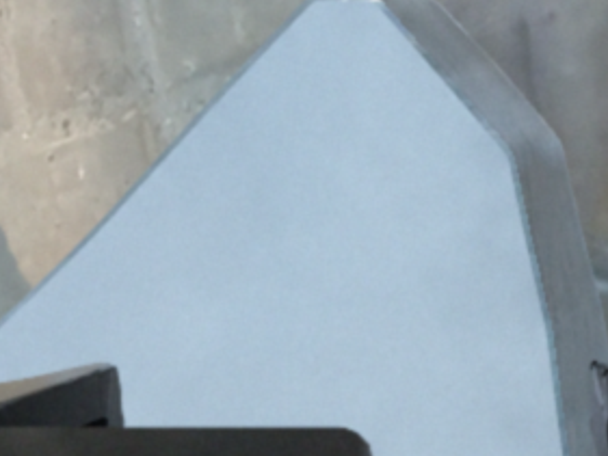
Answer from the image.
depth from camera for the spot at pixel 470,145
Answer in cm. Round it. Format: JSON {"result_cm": 28}
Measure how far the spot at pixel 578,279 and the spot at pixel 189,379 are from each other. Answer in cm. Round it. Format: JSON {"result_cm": 15}
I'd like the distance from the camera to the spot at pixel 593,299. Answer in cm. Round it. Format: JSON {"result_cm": 29}
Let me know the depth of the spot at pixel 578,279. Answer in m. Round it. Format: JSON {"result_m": 0.29}
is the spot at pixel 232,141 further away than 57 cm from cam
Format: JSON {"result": false}
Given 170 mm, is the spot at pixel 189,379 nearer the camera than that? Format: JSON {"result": false}
